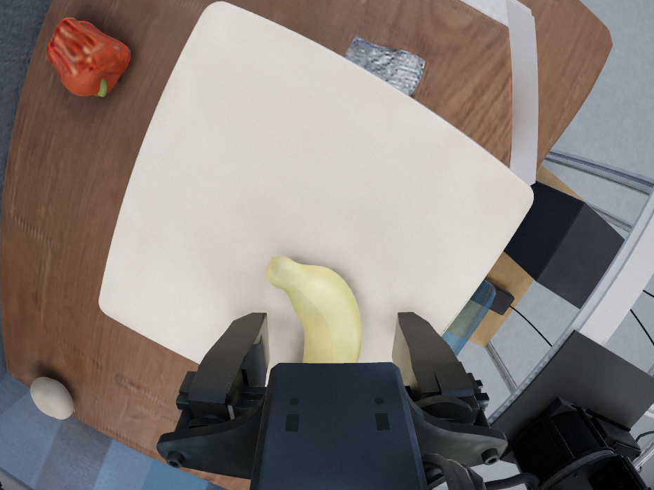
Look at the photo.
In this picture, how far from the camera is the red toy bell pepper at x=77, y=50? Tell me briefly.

Close to 0.164 m.

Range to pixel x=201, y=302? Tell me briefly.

0.151 m or so.

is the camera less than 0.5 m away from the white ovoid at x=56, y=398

yes

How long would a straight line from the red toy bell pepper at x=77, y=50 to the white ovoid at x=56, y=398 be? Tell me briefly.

0.331 m

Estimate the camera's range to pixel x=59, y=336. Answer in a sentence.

It's about 0.285 m away.

